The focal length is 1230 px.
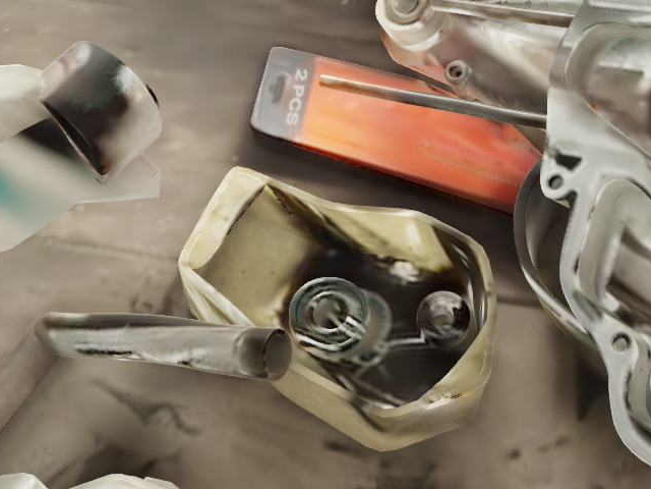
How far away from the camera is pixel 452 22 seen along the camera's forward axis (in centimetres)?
70.8

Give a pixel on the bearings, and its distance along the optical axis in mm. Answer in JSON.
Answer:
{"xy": [309, 337], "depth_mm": 673}

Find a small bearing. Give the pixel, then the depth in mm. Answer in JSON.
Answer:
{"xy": [428, 313], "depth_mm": 677}

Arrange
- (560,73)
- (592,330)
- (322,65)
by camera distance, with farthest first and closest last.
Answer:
(322,65)
(560,73)
(592,330)

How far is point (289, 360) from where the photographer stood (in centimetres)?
59.5

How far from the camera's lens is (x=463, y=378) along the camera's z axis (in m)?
0.622

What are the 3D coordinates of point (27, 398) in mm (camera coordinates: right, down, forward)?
(-161, 84, 664)

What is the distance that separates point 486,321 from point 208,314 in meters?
0.153

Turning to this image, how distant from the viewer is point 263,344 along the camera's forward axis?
22.80 inches

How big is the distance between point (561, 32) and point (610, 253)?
0.148 meters

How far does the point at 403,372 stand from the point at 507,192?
132 millimetres

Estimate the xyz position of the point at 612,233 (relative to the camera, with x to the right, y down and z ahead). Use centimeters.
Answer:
(14.0, -0.5, 59.8)

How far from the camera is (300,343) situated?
67.7 centimetres

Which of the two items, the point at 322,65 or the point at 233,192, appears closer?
the point at 233,192

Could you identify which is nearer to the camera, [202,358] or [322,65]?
[202,358]

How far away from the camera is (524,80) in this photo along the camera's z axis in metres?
0.682

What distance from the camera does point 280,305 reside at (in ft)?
2.280

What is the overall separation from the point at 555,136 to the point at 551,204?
11.0cm

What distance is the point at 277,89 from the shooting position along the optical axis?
767 mm
